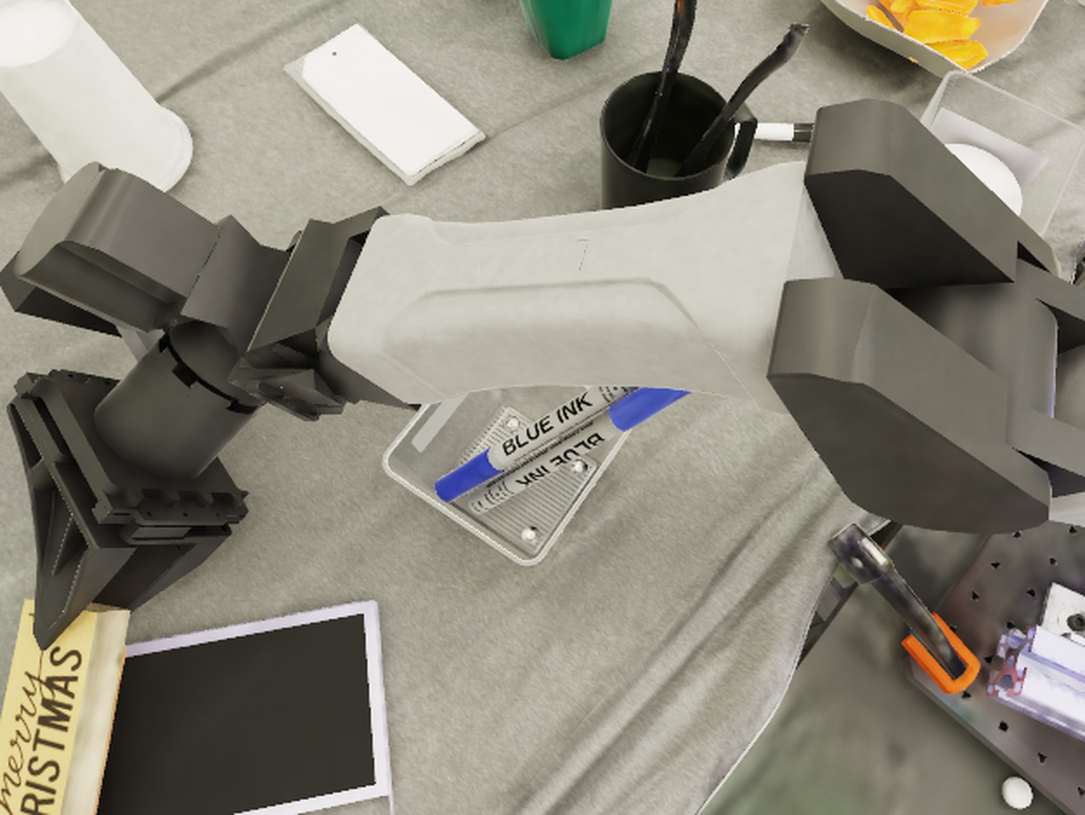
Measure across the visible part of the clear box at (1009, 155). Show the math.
Physical size ≈ 10.2 cm
Opposite edges: (923, 113), (1067, 184)
Apparent size = sqrt((1067 - 923)^2 + (184 - 113)^2) = 161 px
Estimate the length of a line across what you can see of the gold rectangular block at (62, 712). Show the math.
Physical size ≈ 5.5 cm
Opposite edges: (3, 702), (112, 722)
Apparent size = sqrt((112 - 3)^2 + (722 - 702)^2) = 111 px
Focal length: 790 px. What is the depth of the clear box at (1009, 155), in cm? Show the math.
Distance from the camera = focal length * physical size / apparent size = 790 * 10.2 / 161 = 50.0 cm
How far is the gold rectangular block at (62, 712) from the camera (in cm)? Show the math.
Distance from the camera = focal length * physical size / apparent size = 790 * 5.5 / 111 = 39.1 cm
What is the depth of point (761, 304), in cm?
21.3
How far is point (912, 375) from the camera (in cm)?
20.4
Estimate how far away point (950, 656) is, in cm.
44.5
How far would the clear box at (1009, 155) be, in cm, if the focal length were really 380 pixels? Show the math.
Distance from the camera = focal length * physical size / apparent size = 380 * 10.2 / 161 = 24.1 cm
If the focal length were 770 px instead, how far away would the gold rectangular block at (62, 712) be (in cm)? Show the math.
Distance from the camera = focal length * physical size / apparent size = 770 * 5.5 / 111 = 38.2 cm
